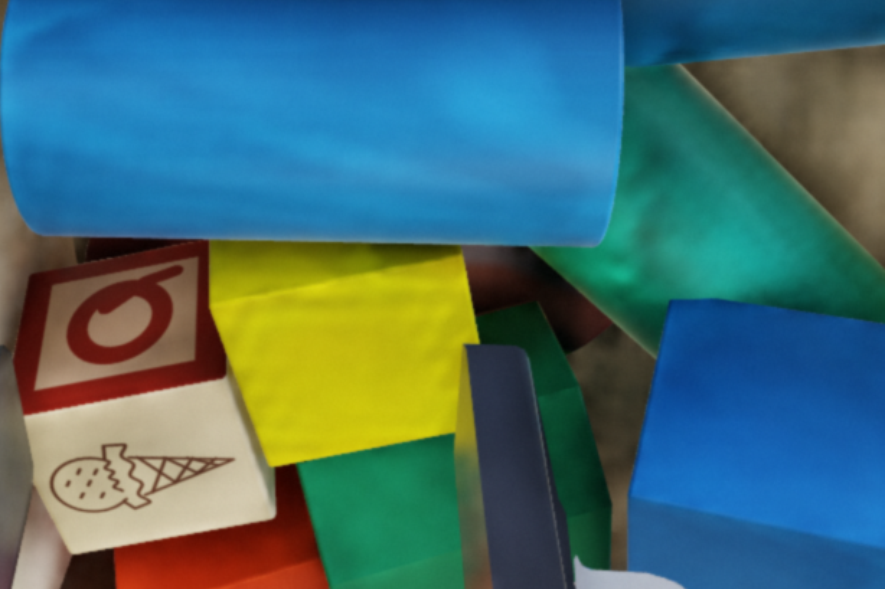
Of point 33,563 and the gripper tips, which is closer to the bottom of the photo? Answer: Point 33,563 is nearer the bottom of the photo than the gripper tips.
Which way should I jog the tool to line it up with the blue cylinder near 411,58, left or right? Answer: I'd say right.
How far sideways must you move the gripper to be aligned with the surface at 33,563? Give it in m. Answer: For the surface at 33,563: 0.032 m to the left.
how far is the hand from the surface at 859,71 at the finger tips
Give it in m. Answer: Distance is 0.093 m.
